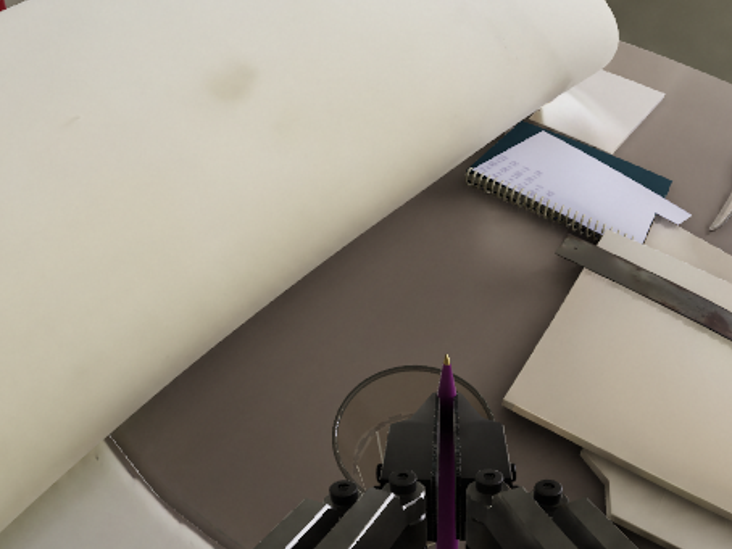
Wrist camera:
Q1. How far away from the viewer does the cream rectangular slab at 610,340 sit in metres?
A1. 0.433m

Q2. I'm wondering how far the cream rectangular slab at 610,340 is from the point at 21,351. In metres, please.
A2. 0.428m

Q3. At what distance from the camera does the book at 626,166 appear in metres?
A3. 0.618m

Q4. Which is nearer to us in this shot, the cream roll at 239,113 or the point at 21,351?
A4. the point at 21,351

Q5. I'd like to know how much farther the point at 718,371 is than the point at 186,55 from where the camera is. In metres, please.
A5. 0.079m

